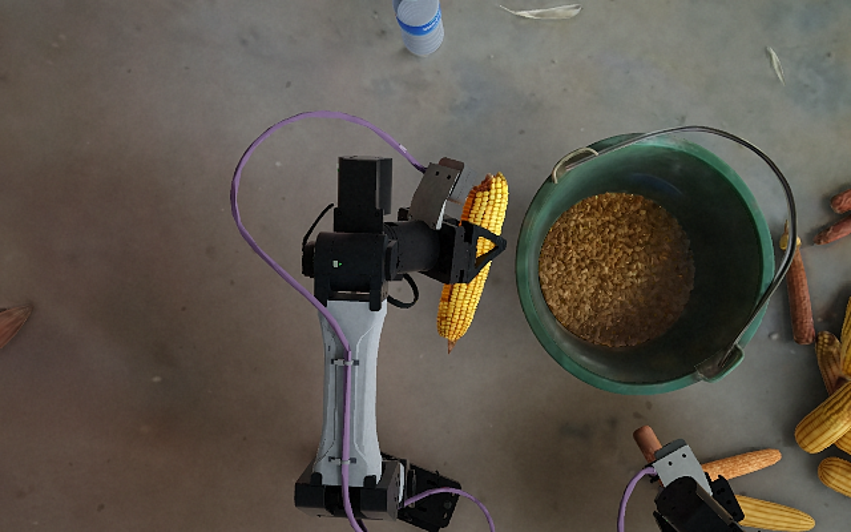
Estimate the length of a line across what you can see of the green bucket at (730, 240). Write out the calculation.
Physical size ≈ 31.0 cm
Edges: (534, 195), (765, 311)
Size in the image = √((765 − 534)² + (311 − 195)²) = 258 px
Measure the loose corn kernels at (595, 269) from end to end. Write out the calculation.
Physical size ≈ 22.9 cm
Edges: (538, 269), (695, 269)
Size in the image = 695 − 538 = 157 px
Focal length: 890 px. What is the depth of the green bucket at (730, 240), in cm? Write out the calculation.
Depth = focal length × physical size / size in the image = 890 × 31.0 / 258 = 106.9 cm
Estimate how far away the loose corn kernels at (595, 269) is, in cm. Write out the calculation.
Depth = focal length × physical size / size in the image = 890 × 22.9 / 157 = 129.8 cm
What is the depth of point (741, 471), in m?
1.277
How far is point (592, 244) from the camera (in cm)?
130.5
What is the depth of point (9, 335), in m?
1.391
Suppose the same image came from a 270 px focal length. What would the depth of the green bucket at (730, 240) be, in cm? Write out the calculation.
Depth = focal length × physical size / size in the image = 270 × 31.0 / 258 = 32.4 cm
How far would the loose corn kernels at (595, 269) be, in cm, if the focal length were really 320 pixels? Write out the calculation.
Depth = focal length × physical size / size in the image = 320 × 22.9 / 157 = 46.7 cm
